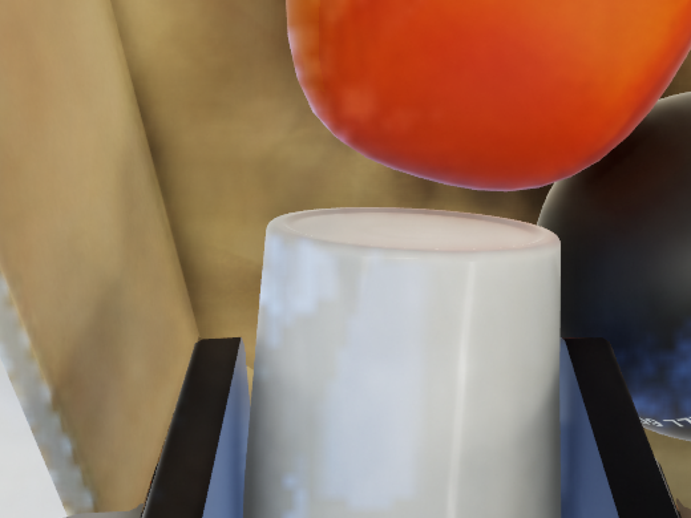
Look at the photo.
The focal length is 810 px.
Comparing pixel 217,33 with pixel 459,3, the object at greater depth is pixel 217,33.
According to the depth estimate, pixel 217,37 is 14 cm from the camera.
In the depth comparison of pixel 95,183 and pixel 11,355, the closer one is pixel 11,355.
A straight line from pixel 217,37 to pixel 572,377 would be 8 cm long.
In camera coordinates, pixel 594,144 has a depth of 10 cm.
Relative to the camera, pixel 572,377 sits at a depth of 10 cm.
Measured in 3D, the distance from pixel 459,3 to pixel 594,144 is 3 cm.
